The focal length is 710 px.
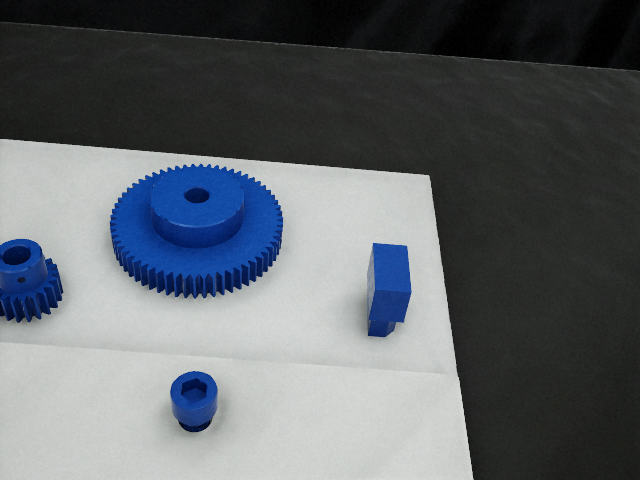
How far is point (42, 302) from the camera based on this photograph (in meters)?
0.228

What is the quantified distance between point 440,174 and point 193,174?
0.114 m

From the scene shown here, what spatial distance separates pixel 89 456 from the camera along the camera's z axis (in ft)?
0.599

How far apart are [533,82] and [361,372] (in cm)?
23.2

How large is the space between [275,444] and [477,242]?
13.1 centimetres

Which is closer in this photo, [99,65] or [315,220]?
[315,220]

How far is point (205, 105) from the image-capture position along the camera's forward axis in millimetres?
336

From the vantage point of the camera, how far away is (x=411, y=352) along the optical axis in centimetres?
23.4

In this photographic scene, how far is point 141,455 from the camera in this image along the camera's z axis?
18.4 centimetres

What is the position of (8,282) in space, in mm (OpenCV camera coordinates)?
(-96, 13, 220)

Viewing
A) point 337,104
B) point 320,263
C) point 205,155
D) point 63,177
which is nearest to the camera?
point 320,263

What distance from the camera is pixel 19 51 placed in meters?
0.355

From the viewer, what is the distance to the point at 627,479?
0.214m

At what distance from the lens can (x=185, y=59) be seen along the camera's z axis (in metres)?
0.364

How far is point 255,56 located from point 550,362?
220 millimetres

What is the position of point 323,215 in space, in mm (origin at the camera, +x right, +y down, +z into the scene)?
(1, -10, 278)

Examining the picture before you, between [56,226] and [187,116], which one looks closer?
[56,226]
